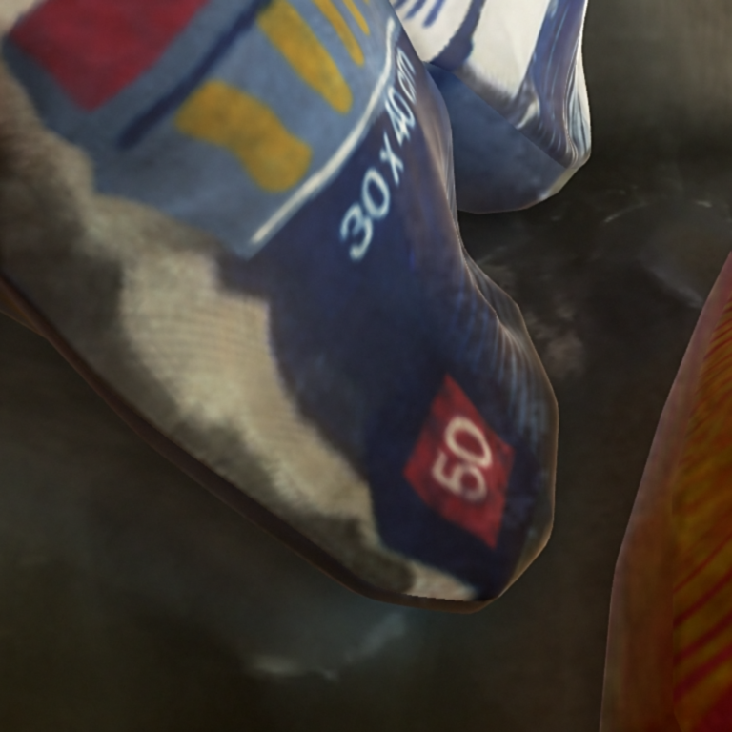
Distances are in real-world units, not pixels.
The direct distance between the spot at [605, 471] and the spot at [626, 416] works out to 0.028 metres.
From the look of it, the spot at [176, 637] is 0.201 metres from the camera.
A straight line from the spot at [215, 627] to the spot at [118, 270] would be 0.096 metres long.
